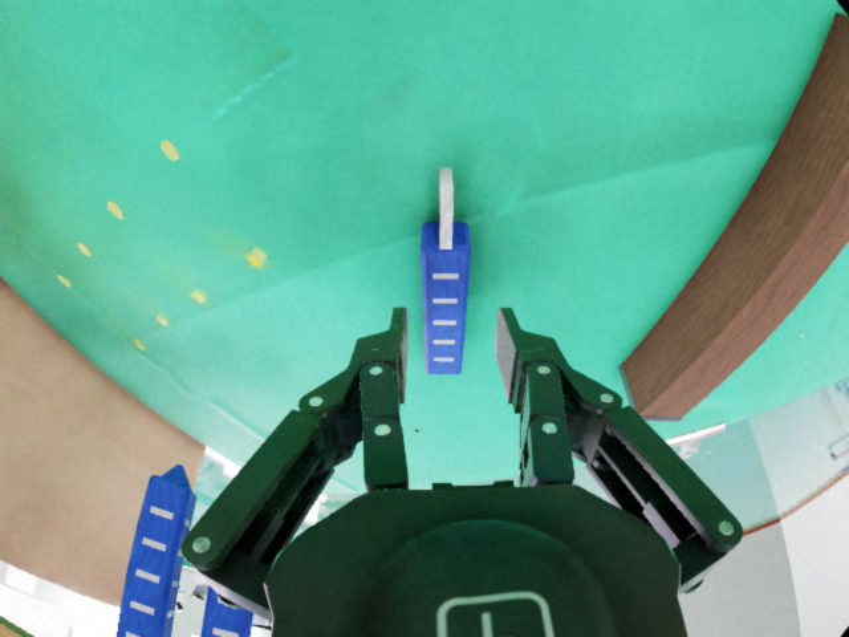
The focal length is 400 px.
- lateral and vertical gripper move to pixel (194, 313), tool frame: left by 159 mm, then down by 19 mm
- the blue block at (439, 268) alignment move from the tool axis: left by 5 mm, then up by 22 mm
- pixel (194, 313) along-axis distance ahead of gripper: 52 mm
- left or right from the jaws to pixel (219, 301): left
